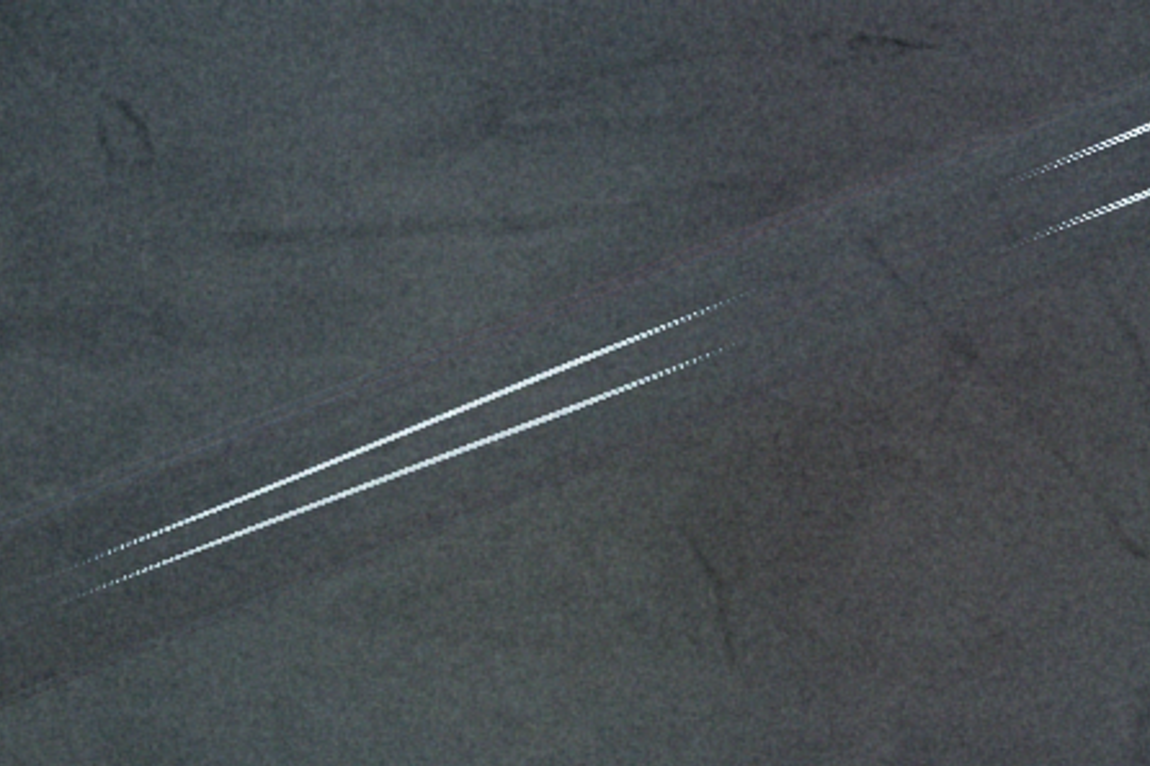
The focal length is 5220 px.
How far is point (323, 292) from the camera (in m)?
0.479
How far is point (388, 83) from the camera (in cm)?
51.0
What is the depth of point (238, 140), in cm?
50.2
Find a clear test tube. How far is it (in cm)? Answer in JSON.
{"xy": [225, 537], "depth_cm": 42.8}
